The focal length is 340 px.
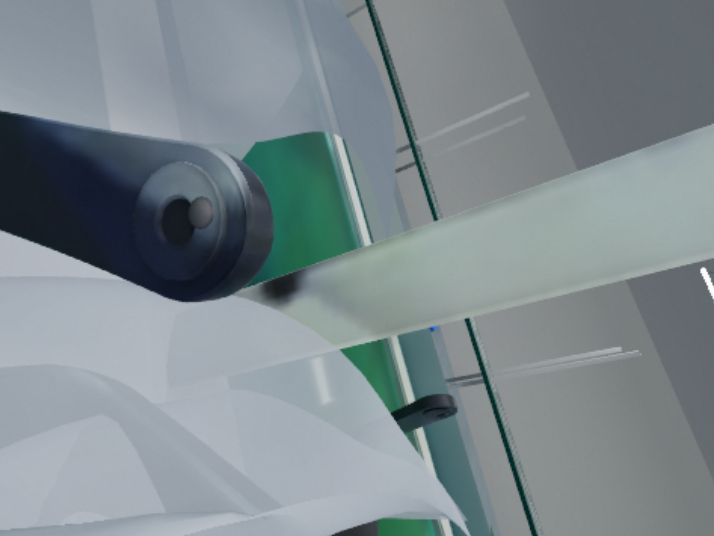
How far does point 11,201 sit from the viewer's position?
99 mm

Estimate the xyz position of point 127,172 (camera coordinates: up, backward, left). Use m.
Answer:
(0.024, -0.082, 0.058)

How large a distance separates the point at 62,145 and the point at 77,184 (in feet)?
0.043

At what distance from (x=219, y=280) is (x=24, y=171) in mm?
78

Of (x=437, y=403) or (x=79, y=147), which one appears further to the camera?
(x=437, y=403)

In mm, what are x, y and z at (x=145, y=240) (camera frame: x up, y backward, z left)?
(6, -78, 50)

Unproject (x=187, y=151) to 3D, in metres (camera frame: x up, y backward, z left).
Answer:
(0.027, -0.076, 0.039)

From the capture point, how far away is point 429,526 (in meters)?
0.533

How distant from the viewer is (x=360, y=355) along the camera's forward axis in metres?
0.481

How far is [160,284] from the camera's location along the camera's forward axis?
79 mm

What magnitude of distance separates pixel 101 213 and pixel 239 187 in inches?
1.72

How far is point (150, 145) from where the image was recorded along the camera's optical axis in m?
0.080

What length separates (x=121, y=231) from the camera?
83mm

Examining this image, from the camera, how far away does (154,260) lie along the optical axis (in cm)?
7.7

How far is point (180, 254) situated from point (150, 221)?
0.012 metres

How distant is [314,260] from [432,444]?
1.508 ft

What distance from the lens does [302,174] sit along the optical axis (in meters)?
0.487

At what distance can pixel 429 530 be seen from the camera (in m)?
0.526
